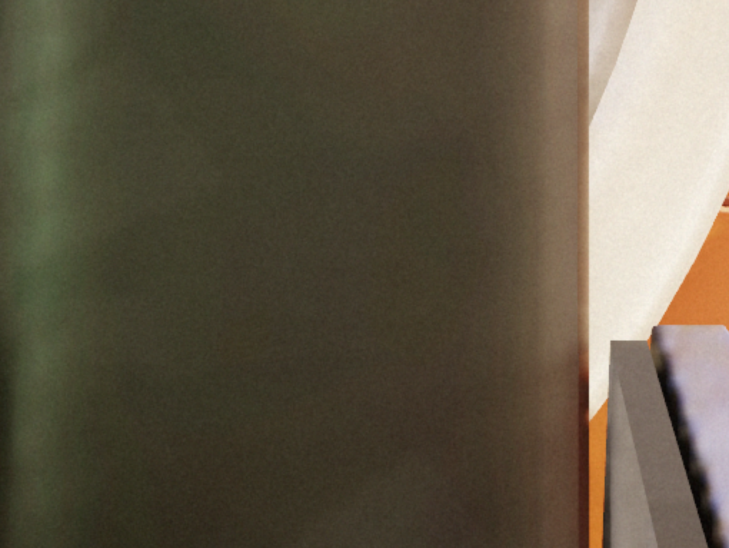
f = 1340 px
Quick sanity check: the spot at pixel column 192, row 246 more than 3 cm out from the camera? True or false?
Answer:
true
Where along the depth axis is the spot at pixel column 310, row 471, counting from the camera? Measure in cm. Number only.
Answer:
7.2
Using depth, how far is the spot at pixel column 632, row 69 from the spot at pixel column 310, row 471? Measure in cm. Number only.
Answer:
9.4
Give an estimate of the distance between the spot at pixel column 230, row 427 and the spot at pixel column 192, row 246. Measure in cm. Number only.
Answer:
1.0
